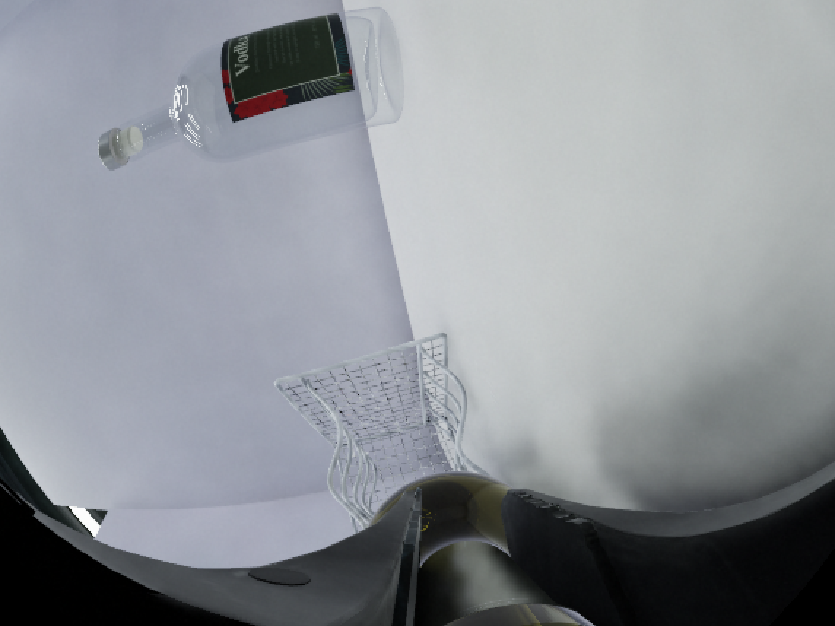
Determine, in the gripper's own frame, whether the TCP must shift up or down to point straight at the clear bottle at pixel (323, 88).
up
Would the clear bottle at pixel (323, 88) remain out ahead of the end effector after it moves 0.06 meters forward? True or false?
True.
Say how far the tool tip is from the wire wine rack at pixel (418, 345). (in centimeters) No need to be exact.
19
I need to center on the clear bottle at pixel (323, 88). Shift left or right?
left
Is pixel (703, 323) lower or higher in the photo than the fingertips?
Higher.
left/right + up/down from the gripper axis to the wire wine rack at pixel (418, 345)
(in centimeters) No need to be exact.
left 2, down 5
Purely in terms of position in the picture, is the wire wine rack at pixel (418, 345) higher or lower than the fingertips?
Higher.
